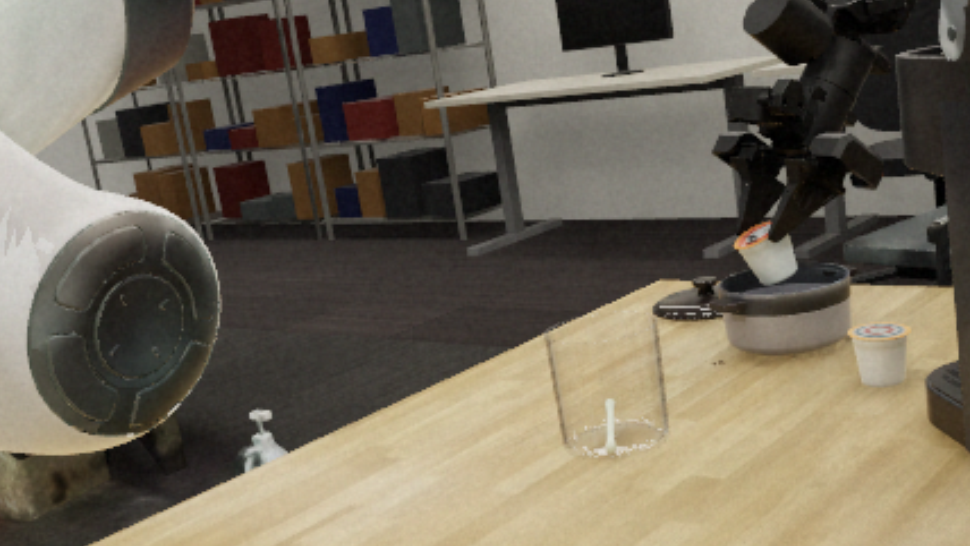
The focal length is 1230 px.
The clear container at x=594, y=350 has a width of 8 cm.
Out of the clear container at x=594, y=350 and the coffee capsule at x=769, y=254, closest to the camera is the clear container.
The z-distance from the camera to the grey round pot at x=812, y=300 is 110 cm.
